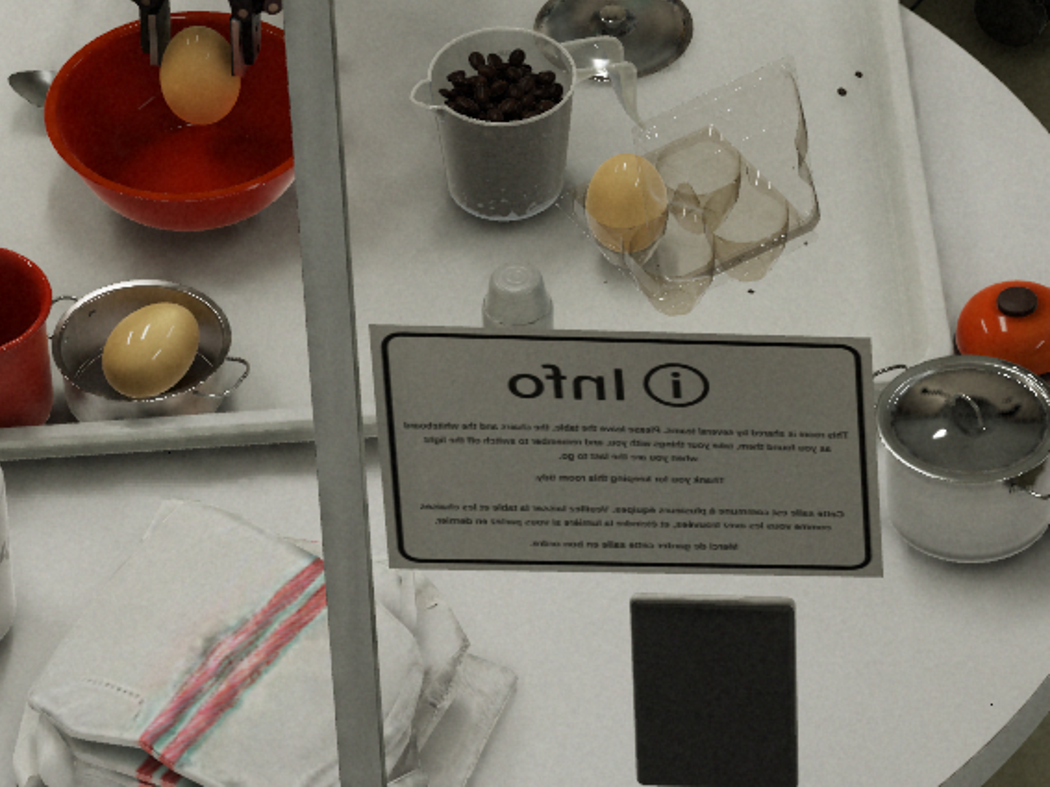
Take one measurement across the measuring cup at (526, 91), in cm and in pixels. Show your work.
Actual size: about 9.3 cm
Opposite edges: (499, 28), (564, 181)
Size in pixels = sqrt((564 - 499)^2 + (181 - 28)^2) = 166 px
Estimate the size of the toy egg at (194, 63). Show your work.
Actual size: about 5.6 cm
Opposite edges: (184, 29), (213, 122)
Size in pixels = sqrt((213 - 184)^2 + (122 - 29)^2) = 97 px
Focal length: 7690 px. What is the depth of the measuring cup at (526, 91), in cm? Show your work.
Distance from the camera = focal length * actual size / size in pixels = 7690 * 9.3 / 166 = 430.8 cm
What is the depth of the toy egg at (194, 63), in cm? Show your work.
Distance from the camera = focal length * actual size / size in pixels = 7690 * 5.6 / 97 = 444.0 cm
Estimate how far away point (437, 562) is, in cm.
337.8
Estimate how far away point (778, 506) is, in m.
3.332
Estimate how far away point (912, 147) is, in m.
4.296
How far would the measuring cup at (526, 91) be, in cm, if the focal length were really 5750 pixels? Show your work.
Distance from the camera = focal length * actual size / size in pixels = 5750 * 9.3 / 166 = 322.1 cm
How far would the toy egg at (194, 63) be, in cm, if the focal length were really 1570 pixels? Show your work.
Distance from the camera = focal length * actual size / size in pixels = 1570 * 5.6 / 97 = 90.6 cm
